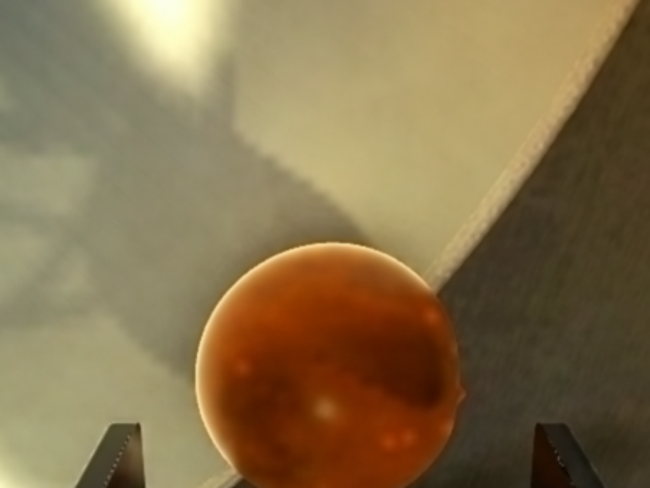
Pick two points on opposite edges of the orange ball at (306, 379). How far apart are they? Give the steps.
Real size ~ 6.7 cm
Endpoints: (198, 401), (457, 351)
Size in pixels = sqrt((457 - 198)**2 + (401 - 351)**2) = 264 px
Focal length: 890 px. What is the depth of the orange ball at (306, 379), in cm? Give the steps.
Distance from the camera = focal length * real size / size in pixels = 890 * 6.7 / 264 = 22.6 cm
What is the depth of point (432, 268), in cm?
27.0
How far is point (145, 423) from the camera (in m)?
0.29
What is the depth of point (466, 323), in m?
1.40
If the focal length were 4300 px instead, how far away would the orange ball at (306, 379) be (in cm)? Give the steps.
Distance from the camera = focal length * real size / size in pixels = 4300 * 6.7 / 264 = 109.1 cm
